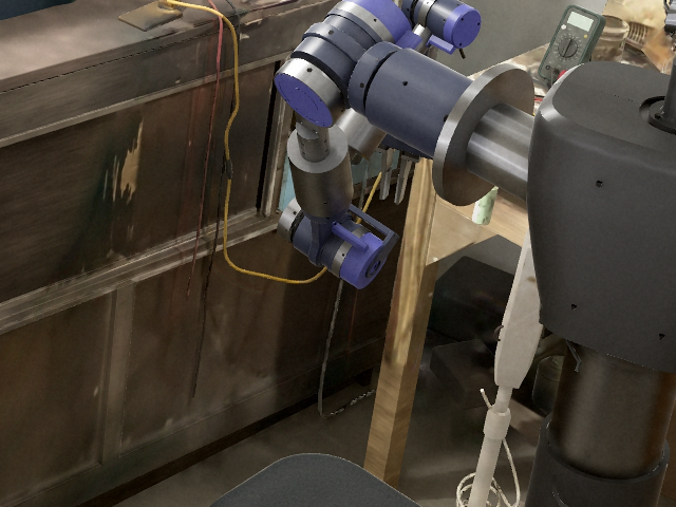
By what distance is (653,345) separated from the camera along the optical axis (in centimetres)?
213.2

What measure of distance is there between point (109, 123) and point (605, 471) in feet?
3.865

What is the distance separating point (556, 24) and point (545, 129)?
1995mm

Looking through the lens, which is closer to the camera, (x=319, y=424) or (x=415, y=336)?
(x=415, y=336)

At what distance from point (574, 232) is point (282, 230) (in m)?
0.648

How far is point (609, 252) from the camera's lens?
209.6cm

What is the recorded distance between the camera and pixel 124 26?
120.98 inches

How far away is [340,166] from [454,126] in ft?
0.997

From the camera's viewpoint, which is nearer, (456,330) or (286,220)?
(286,220)

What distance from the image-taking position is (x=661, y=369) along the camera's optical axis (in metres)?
2.145

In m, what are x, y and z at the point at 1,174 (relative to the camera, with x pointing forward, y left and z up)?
(2.988, 0.523, 0.122)

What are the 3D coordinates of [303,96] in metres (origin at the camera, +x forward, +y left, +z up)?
(2.303, 0.041, 0.188)

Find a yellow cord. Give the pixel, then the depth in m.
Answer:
[227, 168], 3.311 m

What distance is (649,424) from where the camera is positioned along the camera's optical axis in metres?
2.245

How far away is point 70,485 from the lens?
11.277 ft

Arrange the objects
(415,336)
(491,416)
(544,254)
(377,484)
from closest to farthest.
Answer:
(544,254), (377,484), (491,416), (415,336)

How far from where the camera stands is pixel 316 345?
3.818m

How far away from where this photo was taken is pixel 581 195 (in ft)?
6.815
